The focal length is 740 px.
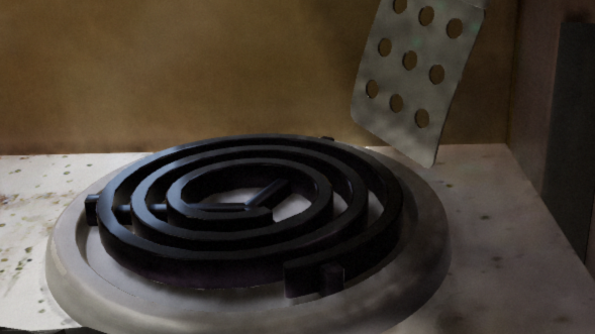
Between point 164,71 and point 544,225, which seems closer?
point 544,225

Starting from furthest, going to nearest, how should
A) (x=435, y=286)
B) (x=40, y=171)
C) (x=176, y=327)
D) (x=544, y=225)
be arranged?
(x=40, y=171), (x=544, y=225), (x=435, y=286), (x=176, y=327)

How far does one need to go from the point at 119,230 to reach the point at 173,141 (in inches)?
4.06

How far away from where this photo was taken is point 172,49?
0.31 meters

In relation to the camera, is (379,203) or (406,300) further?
(379,203)

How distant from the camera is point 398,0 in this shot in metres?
0.30

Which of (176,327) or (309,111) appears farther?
(309,111)

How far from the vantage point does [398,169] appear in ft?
0.90

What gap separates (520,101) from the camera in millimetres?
301

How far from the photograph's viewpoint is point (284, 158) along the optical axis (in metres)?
0.28

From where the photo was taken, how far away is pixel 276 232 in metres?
0.22

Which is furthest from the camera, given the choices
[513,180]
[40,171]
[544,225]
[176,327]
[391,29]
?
[40,171]

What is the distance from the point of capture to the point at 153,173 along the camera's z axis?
266mm

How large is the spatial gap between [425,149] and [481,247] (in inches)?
3.81

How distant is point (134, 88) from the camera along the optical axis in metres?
0.32

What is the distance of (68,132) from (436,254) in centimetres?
17.9

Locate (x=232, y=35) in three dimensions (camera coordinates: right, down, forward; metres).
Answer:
(-0.027, -0.054, 0.306)

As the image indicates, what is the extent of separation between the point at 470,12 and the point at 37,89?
224 mm

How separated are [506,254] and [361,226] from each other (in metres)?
0.05

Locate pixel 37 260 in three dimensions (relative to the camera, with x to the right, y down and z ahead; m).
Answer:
(-0.086, 0.031, 0.245)

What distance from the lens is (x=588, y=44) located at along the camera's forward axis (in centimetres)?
22.4

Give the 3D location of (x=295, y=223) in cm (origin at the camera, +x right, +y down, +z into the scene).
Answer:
(-0.1, 1.7, 22.8)

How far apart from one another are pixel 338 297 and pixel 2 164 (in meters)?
0.18
